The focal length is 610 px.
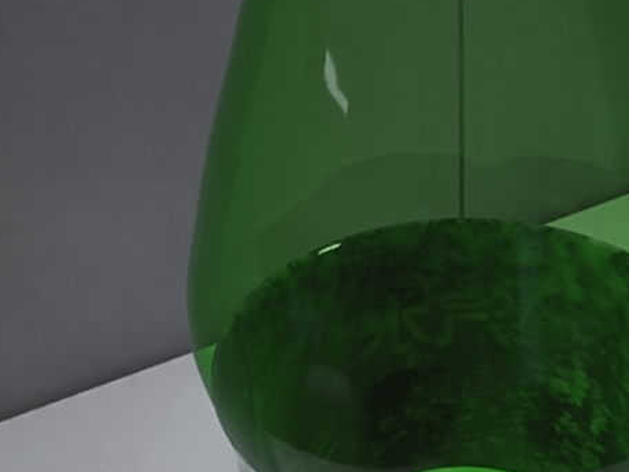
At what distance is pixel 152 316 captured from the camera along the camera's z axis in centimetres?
37.4

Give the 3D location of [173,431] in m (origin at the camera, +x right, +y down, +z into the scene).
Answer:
(-0.067, 0.099, 0.326)

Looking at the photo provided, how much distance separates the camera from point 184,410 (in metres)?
0.34

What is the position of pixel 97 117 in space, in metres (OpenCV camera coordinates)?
(-0.100, -0.057, 0.325)

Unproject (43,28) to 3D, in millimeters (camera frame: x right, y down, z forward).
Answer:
(-116, -92, 303)

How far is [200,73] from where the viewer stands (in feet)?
1.10

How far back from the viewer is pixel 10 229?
33.0 centimetres

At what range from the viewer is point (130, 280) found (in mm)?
361

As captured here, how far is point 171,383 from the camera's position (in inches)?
14.28

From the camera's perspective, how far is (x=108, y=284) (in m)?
0.36

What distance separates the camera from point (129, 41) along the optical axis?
0.32 meters

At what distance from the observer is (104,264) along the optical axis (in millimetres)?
353
